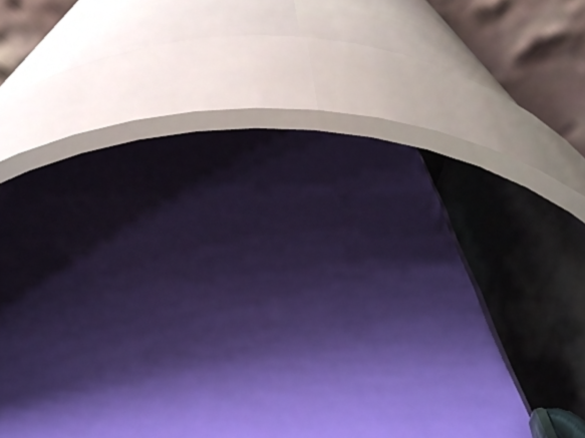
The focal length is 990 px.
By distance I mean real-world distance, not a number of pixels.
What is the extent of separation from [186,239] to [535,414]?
49 millimetres

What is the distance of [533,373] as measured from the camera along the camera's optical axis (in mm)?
141

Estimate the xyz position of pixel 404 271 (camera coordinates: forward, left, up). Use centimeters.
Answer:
(11.9, -1.3, -0.6)

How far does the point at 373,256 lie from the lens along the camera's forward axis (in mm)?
121

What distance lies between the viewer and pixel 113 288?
0.12 m

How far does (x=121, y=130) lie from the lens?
7.3cm

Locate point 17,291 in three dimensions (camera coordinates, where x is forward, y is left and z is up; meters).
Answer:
(0.115, 0.032, -0.009)

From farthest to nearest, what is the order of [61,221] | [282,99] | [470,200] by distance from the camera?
[470,200] → [61,221] → [282,99]

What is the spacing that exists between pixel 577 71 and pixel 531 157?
0.402ft

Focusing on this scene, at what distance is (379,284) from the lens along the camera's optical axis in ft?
0.38

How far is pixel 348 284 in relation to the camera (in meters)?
0.12

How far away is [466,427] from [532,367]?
0.155 ft

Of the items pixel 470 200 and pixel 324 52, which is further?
pixel 470 200

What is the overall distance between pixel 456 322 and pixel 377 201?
0.084ft

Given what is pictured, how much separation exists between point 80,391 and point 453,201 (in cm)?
10.3

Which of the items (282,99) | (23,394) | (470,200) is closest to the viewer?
(282,99)

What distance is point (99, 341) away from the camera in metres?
0.11

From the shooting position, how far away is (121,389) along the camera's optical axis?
0.10 meters

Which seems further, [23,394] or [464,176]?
[464,176]

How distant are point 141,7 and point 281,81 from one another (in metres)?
0.04

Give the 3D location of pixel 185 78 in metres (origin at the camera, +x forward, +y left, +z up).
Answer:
(0.078, 0.009, 0.011)

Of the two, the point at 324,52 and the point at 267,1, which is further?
the point at 267,1

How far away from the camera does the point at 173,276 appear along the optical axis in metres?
0.12
